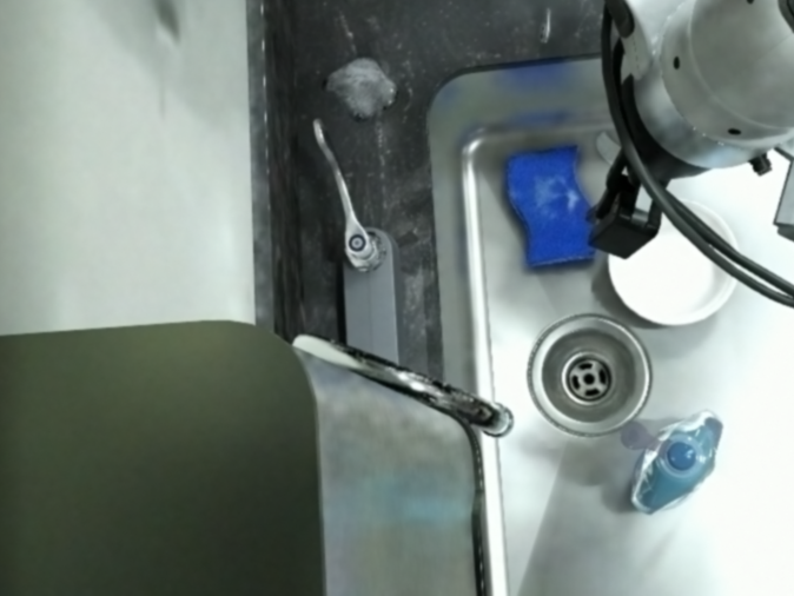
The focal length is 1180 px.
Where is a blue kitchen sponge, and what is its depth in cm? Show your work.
Position in the image: (556, 218)
Edge pixels: (540, 150), (560, 262)
Size in pixels = √((560 − 540)² + (262 − 150)²) = 114 px
Actual size ≈ 11.1 cm
Distance = focal length × actual size ÷ size in pixels = 1180 × 11.1 ÷ 114 = 114.9 cm
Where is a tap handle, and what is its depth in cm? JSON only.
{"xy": [354, 230], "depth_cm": 96.9}
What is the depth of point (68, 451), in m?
0.315
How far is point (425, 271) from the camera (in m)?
1.018
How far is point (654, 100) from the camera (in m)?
0.609
